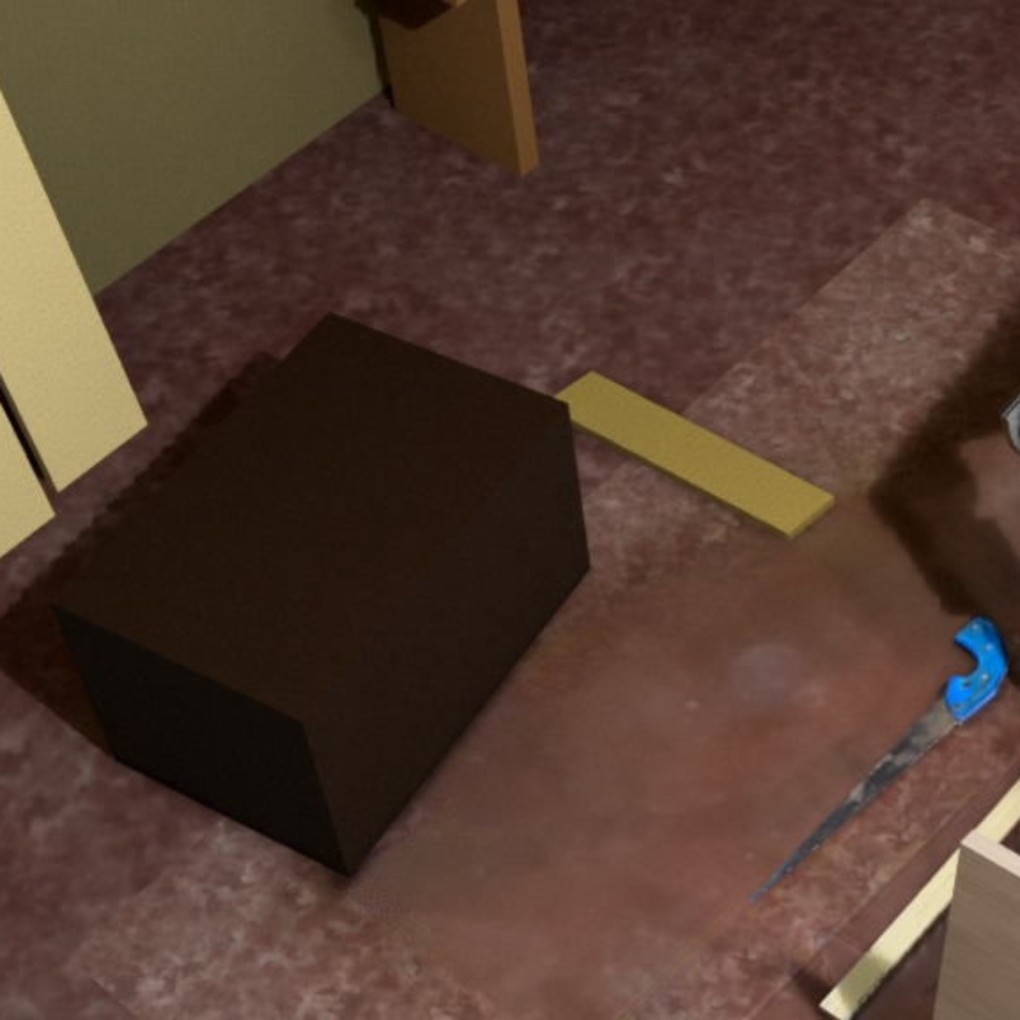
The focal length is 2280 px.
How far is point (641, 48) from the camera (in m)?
3.658
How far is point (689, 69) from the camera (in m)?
3.612
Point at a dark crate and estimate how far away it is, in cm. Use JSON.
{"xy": [362, 463], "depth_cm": 265.7}
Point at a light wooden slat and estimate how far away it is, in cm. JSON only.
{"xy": [866, 981], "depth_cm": 248.0}
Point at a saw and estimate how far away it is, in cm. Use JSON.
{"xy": [960, 691], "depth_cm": 272.6}
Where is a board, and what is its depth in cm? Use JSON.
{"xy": [700, 468], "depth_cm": 300.5}
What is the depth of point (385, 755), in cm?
260.0
